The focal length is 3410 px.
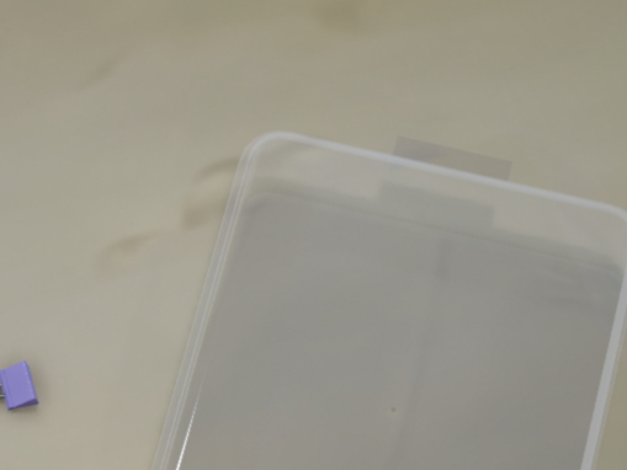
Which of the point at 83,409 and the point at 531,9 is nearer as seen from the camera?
the point at 83,409

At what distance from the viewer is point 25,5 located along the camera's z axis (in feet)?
4.381

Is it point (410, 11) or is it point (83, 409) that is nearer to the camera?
point (83, 409)

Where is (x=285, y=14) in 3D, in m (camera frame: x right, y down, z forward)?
(-0.011, -0.087, 1.337)

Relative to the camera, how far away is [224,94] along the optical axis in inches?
51.98

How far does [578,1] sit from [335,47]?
0.098 metres

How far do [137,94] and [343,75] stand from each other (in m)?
0.080

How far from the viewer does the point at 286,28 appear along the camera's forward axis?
52.53 inches

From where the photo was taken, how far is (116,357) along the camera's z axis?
49.93 inches

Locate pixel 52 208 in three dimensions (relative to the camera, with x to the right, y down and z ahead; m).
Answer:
(-0.099, -0.010, 1.295)

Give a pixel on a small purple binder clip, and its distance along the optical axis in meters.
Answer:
[10,377], 1.259 meters

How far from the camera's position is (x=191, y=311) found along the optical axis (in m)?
1.278

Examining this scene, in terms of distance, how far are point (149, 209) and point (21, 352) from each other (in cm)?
7.6

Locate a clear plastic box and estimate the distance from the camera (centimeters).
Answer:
(260,427), 125.6 centimeters

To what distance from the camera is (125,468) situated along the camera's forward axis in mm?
1248

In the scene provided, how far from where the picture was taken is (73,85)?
1.320 metres

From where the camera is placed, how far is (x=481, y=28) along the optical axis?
1.337 m

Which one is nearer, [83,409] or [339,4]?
[83,409]

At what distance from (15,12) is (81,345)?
14.6 centimetres
